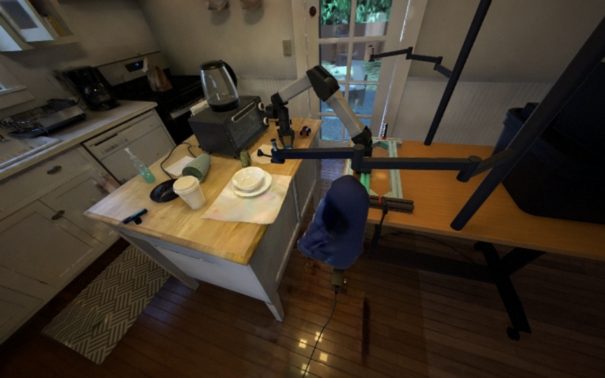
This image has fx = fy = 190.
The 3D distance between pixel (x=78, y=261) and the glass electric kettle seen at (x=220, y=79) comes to 72.0 inches.
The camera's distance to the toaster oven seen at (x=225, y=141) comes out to 37.5 inches.
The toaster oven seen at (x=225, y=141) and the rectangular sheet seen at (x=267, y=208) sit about 17.1 inches from each other.
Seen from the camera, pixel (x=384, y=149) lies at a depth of 42.2 inches.
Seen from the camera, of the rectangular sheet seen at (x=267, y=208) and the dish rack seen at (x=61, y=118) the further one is the dish rack.
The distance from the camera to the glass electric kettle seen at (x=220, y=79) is 35.1 inches.
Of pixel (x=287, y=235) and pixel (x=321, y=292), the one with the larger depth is pixel (x=321, y=292).
